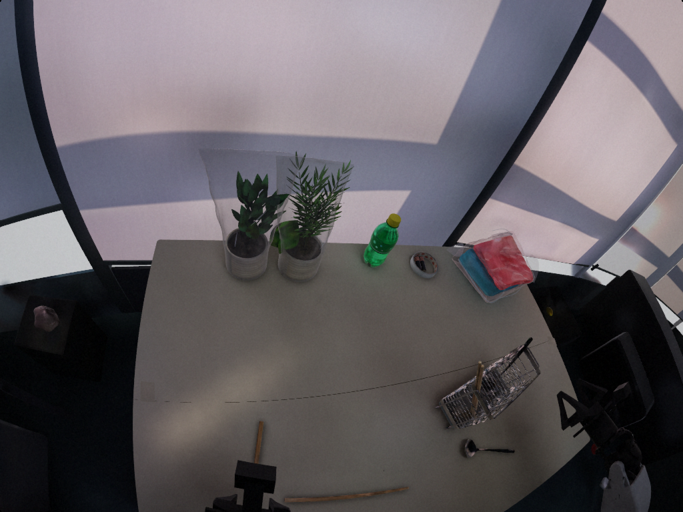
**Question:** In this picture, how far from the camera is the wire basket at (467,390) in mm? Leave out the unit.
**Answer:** 591

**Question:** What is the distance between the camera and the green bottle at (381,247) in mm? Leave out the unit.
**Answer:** 709

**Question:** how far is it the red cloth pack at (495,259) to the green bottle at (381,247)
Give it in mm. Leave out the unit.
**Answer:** 381

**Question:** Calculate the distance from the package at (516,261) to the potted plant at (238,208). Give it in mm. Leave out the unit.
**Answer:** 824

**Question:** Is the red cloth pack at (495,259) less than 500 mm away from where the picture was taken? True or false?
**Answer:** false

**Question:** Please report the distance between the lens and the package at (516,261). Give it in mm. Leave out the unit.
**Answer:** 829

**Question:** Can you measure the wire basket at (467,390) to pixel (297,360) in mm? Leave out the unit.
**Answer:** 397

